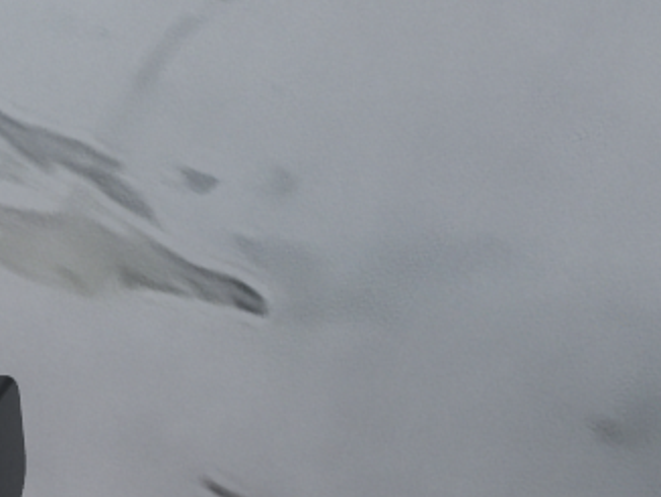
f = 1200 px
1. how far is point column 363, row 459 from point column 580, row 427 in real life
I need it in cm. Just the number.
3.1
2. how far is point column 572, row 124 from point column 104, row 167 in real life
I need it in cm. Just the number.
6.8
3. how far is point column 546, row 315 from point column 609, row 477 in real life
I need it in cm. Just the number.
2.5
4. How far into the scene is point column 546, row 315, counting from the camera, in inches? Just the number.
6.9
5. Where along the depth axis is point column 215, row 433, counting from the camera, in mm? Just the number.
173
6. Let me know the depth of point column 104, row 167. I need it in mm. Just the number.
171
